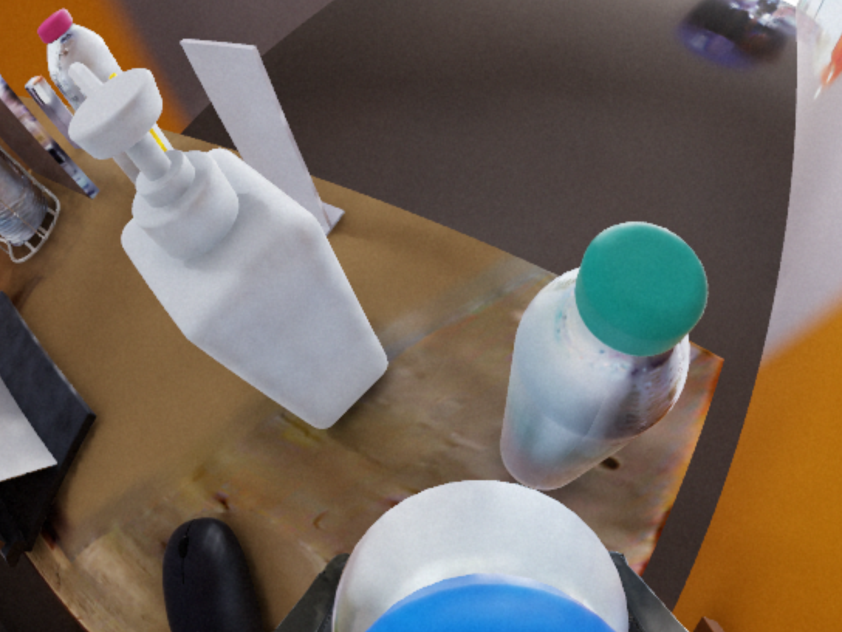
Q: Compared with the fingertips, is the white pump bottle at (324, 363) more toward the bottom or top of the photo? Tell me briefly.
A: The white pump bottle at (324, 363) is closer to the top edge than the fingertips.
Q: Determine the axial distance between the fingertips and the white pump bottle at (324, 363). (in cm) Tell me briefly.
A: Approx. 12.2 centimetres.
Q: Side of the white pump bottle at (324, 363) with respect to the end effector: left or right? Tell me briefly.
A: Looks like left.
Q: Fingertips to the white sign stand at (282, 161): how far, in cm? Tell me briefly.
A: It's 26.6 centimetres.
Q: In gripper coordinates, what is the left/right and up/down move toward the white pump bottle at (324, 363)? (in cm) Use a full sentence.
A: It's 6.7 centimetres left and 1.5 centimetres down in the gripper's frame.
